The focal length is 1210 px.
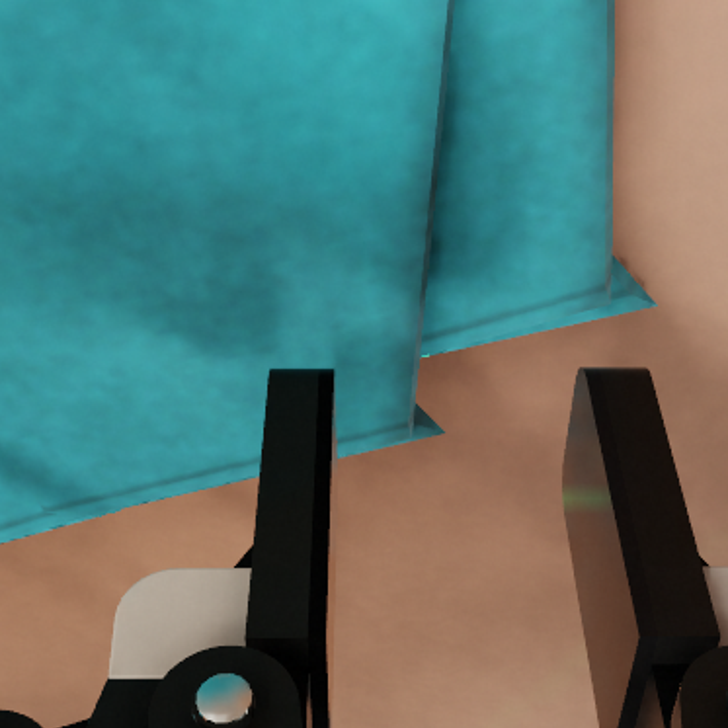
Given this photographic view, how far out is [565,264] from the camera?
15.6cm

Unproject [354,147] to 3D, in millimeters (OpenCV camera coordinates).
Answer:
(-1, -24, 132)

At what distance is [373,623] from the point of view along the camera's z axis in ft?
0.814

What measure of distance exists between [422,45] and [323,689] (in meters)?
0.064

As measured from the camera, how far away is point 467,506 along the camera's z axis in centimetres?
21.6

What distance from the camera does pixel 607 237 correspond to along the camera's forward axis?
15.4 centimetres

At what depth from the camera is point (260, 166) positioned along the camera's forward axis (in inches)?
5.20

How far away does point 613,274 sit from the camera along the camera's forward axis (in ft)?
0.538

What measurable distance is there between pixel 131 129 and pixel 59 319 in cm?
2.9

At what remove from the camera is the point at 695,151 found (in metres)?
0.154

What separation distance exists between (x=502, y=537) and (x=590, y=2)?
12.1 centimetres

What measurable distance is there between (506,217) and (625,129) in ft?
0.063

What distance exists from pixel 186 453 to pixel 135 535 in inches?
2.32

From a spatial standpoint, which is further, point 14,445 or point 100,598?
point 100,598

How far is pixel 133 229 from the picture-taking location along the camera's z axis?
13.6cm

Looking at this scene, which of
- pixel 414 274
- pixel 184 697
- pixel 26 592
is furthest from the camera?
pixel 26 592

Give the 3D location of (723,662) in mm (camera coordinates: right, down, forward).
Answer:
(29, 24, 101)

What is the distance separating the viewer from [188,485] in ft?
0.571

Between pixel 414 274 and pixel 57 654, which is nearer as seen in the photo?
pixel 414 274

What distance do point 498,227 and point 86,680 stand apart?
6.30 inches

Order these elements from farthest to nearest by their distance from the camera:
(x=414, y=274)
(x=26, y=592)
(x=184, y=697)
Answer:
(x=26, y=592), (x=414, y=274), (x=184, y=697)

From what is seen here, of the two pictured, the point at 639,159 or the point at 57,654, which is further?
the point at 57,654

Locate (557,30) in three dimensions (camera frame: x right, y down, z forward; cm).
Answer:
(2.1, -3.6, 12.8)
